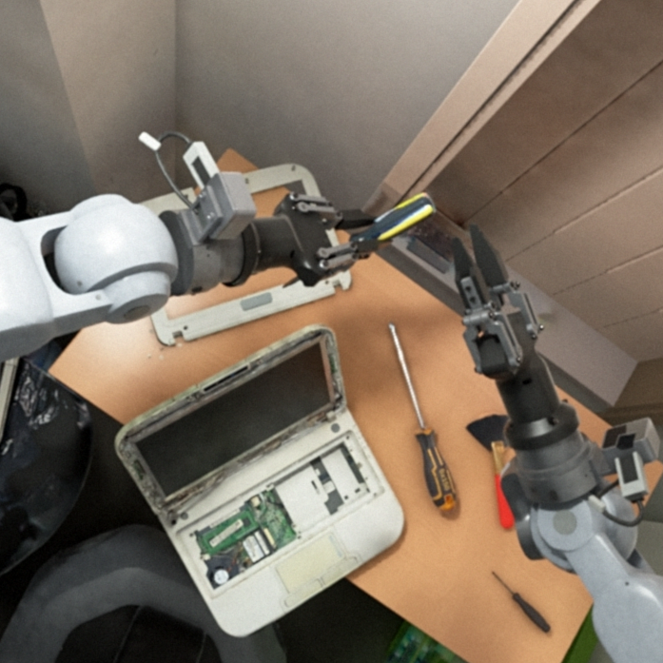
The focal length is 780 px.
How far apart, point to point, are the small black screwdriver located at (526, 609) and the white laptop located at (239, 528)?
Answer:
39.1 cm
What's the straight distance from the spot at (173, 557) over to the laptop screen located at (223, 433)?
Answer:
70.9 cm
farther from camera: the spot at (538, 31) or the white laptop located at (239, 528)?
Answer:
The white laptop located at (239, 528)
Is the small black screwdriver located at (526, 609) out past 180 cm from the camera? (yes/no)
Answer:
No
